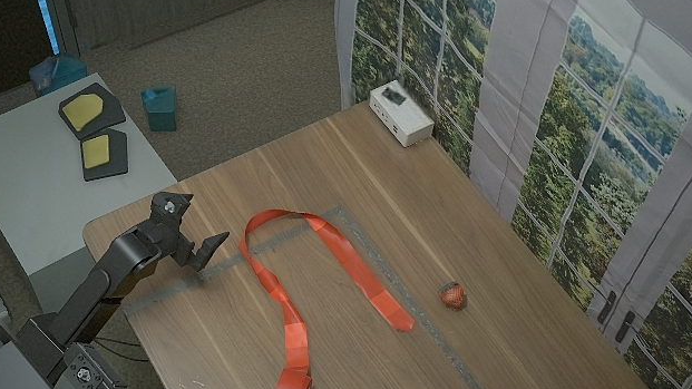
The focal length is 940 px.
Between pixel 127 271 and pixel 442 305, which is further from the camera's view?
pixel 442 305

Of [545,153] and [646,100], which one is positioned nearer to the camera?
[646,100]

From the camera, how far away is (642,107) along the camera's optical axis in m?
1.365

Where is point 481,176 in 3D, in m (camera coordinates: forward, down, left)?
(1.922, -0.036, -0.277)

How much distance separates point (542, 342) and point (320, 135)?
0.628 m

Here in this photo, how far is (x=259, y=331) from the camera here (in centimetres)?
172.3

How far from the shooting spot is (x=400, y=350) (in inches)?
67.57

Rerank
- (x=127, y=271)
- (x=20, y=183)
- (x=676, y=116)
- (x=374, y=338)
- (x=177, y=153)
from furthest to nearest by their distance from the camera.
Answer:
(x=177, y=153) → (x=20, y=183) → (x=374, y=338) → (x=127, y=271) → (x=676, y=116)

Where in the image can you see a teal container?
(49, 65)

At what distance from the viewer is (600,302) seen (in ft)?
5.621

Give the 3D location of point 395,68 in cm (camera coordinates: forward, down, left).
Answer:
(204.6, -27.4, -10.7)

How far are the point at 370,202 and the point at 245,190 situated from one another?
25.3 centimetres

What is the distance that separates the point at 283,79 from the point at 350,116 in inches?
49.31

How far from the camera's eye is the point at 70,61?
2959 mm

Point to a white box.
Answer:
(390, 107)

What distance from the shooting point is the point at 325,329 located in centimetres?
173.3

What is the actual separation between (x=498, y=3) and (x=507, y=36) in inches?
2.27

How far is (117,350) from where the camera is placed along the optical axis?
103.45 inches

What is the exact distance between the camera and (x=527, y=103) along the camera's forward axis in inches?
63.56

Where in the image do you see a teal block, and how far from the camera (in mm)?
[153, 103], 3019 mm
